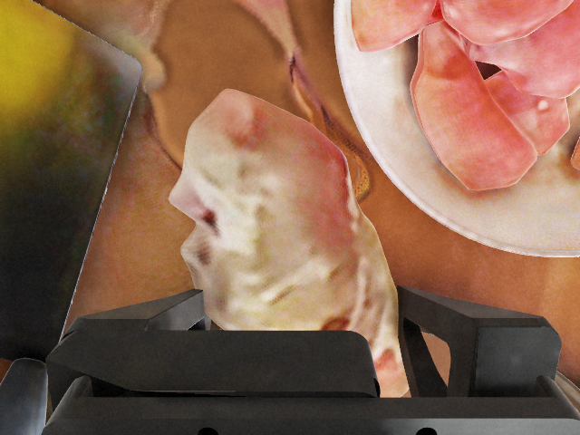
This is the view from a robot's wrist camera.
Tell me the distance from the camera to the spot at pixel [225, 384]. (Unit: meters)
0.109 m.

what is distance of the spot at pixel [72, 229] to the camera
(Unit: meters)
0.266 m.

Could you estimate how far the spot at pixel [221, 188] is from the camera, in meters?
0.177 m.

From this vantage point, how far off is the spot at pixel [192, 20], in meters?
0.251 m.

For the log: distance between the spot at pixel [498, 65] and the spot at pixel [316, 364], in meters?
0.168 m.

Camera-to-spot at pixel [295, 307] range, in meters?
0.186 m.

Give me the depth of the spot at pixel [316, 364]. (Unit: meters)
0.112 m.

